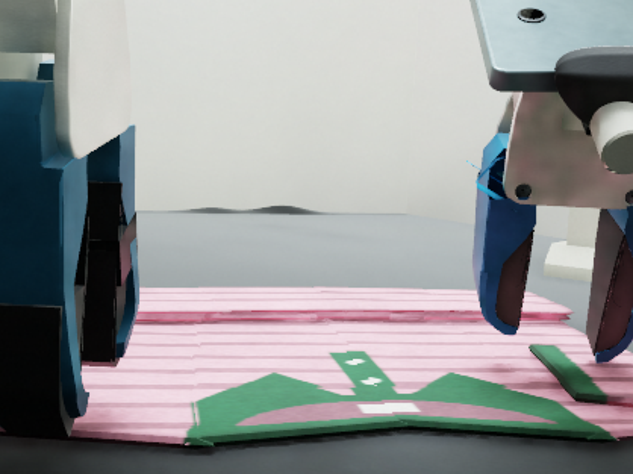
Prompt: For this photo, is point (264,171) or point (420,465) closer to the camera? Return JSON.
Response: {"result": "point (420,465)"}

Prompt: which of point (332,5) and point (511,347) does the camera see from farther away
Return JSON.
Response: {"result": "point (332,5)"}

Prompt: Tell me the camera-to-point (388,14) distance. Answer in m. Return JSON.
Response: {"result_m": 1.5}

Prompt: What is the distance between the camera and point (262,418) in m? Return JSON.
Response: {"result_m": 0.4}

